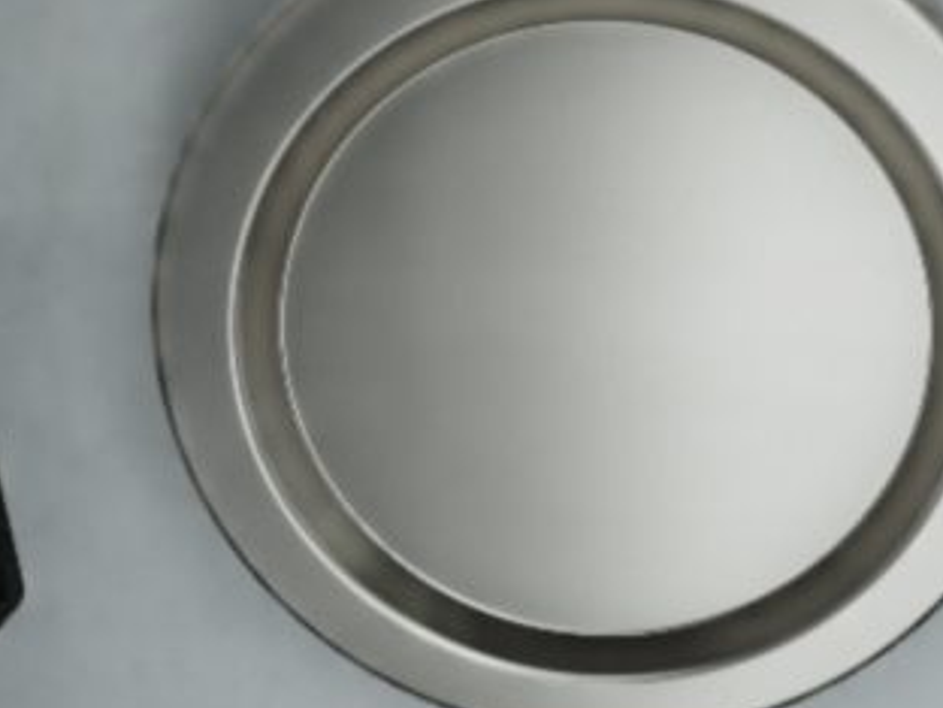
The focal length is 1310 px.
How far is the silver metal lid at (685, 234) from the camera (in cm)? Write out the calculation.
Physical size ≈ 7.0 cm
Edge pixels: (284, 608), (936, 1)
Size in pixels = sqrt((936 - 284)^2 + (608 - 1)^2) = 891 px
Distance from the camera = focal length * physical size / size in pixels = 1310 * 7.0 / 891 = 10.3 cm
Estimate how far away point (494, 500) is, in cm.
11.1
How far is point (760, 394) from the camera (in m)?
0.106
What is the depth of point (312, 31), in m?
0.091
